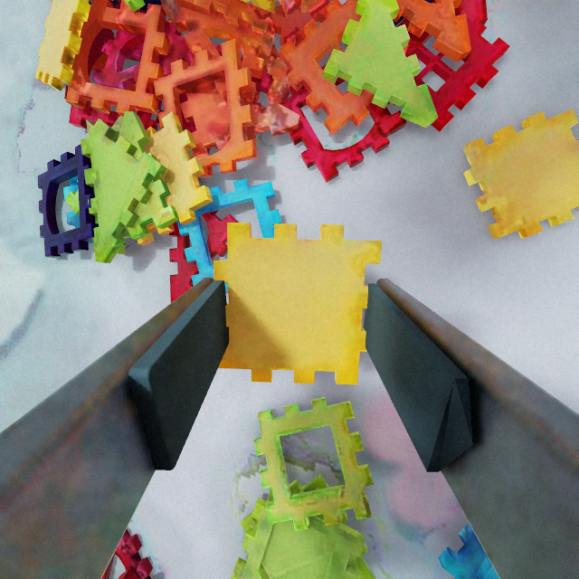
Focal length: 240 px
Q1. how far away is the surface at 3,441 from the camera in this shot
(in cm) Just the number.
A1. 2.4

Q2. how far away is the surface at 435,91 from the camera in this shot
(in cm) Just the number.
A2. 11.6

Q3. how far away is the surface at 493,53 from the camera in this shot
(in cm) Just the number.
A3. 11.3

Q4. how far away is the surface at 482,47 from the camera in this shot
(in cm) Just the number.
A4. 11.4

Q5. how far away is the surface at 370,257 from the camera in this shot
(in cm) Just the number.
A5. 7.3

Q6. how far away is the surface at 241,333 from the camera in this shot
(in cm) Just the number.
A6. 7.7

